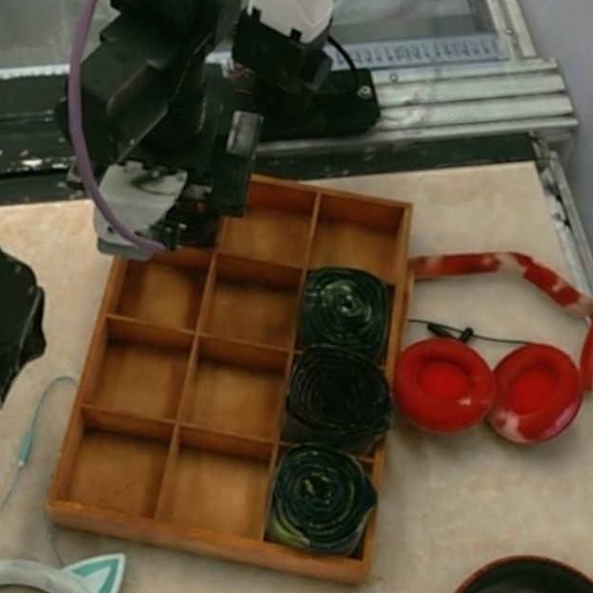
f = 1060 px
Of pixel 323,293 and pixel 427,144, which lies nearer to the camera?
pixel 323,293
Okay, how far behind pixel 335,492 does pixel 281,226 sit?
roughly 172 millimetres
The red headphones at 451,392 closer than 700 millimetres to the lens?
no
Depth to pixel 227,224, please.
roughly 1032 millimetres
